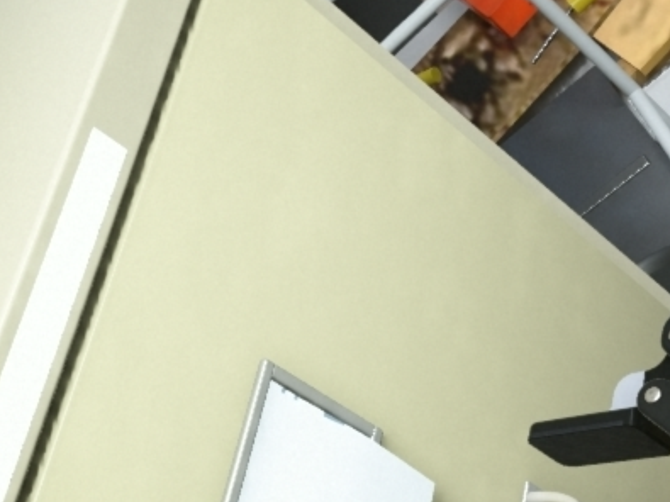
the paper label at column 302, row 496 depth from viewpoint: 36.6 centimeters
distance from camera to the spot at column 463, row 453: 43.2 centimeters
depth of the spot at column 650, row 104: 128.4 centimeters
